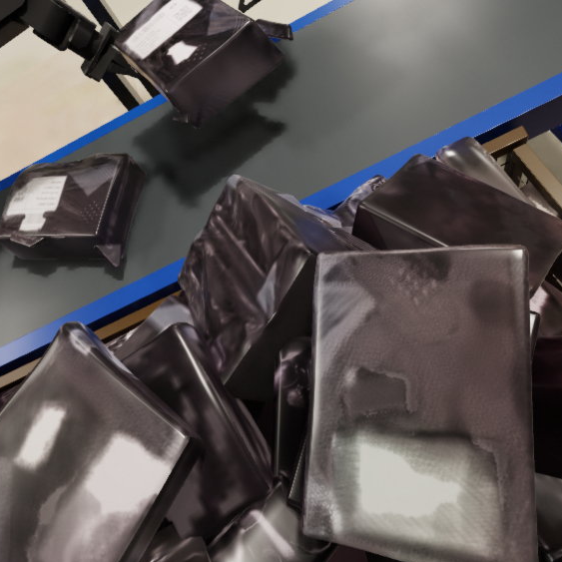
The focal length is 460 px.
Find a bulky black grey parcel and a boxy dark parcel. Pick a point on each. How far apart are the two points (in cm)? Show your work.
Bulky black grey parcel: at (86, 221), depth ≈ 100.8 cm
Boxy dark parcel: at (449, 369), depth ≈ 44.2 cm
Difference across the image ≈ 61.6 cm
Depth difference = 100.8 − 44.2 = 56.6 cm
Distance = √(difference across the image² + depth difference²) = √(61.6² + 56.6²) = 83.7 cm
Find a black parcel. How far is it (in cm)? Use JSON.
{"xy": [201, 67], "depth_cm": 83.9}
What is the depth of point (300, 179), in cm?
100.6
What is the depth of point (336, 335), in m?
0.497
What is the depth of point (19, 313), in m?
1.099
